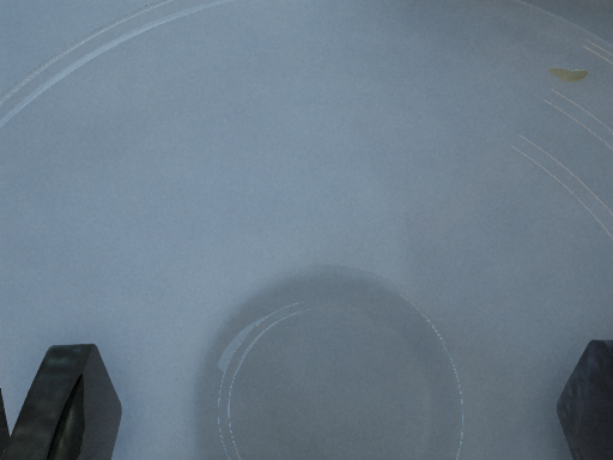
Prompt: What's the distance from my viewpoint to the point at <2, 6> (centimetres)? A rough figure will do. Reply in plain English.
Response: The point at <2, 6> sits about 15 cm away.

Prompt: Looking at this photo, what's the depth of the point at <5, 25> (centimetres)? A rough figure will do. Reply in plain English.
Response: Maybe 15 cm.

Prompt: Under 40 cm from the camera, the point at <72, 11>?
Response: yes

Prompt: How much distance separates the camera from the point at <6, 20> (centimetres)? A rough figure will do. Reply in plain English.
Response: It's roughly 15 cm from the lens.

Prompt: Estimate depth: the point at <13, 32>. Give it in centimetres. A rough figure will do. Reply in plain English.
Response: 15 cm or so.

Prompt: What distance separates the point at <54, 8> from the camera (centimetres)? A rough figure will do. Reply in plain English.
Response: Looks like 15 cm.

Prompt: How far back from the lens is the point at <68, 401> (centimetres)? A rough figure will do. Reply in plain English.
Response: Roughly 8 cm.

